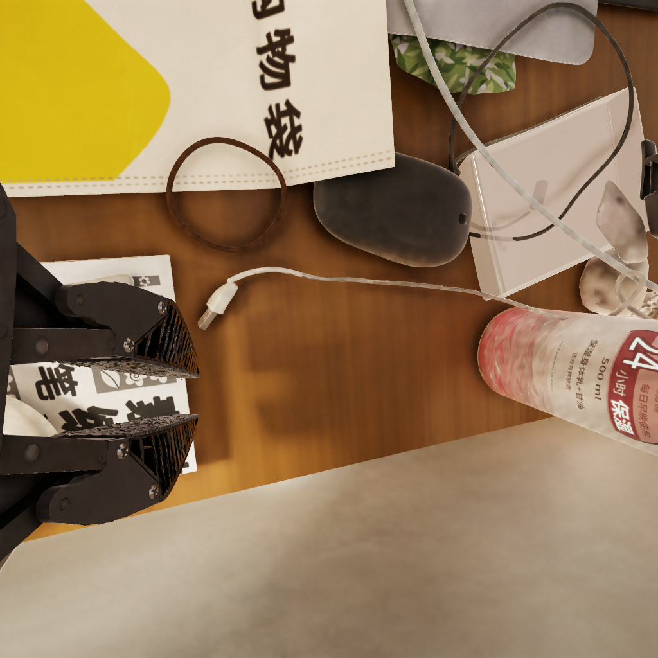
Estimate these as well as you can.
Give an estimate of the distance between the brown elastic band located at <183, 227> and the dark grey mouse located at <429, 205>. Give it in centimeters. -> 14.0 cm.
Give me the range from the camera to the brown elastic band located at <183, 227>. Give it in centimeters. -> 22.5 cm.
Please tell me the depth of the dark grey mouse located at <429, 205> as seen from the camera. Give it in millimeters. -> 237 mm.
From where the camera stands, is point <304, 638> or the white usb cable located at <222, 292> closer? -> Point <304, 638>.
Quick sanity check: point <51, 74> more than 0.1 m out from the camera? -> Yes.
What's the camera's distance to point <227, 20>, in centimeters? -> 22.1 cm.
